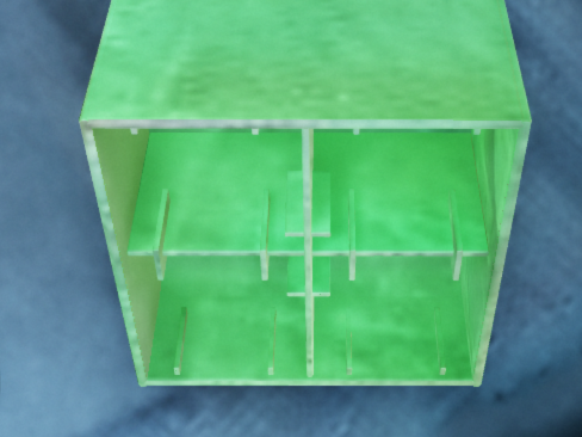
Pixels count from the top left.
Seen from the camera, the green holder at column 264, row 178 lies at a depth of 17cm.
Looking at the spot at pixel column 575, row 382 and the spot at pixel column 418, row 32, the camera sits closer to the spot at pixel column 418, row 32.
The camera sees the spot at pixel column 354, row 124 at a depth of 14cm.
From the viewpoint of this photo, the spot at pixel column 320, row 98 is 14cm away.
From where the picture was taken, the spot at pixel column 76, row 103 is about 20cm away.
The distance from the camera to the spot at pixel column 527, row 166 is 20cm.
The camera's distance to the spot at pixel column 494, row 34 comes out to 15cm.
